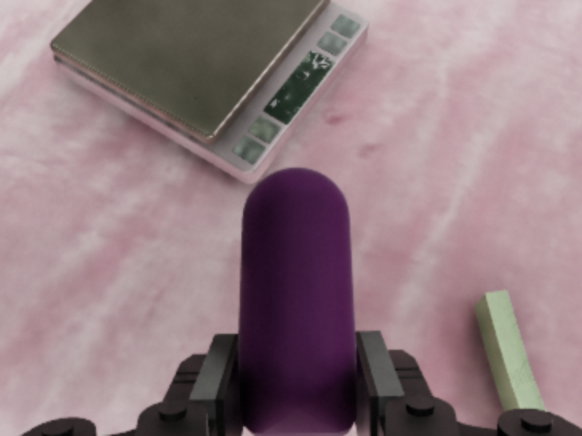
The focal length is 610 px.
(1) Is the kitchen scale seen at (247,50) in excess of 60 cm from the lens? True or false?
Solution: False.
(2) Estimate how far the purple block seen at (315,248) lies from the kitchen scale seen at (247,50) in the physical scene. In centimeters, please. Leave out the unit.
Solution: 17.0
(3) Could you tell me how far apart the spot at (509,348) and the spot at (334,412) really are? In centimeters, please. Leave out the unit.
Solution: 11.3
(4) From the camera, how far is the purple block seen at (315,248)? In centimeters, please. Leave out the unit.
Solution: 13.2
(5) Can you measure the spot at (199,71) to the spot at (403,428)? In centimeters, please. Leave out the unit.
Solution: 20.9
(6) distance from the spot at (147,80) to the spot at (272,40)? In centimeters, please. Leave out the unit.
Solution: 5.9
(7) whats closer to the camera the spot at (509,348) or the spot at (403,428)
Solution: spot at (403,428)
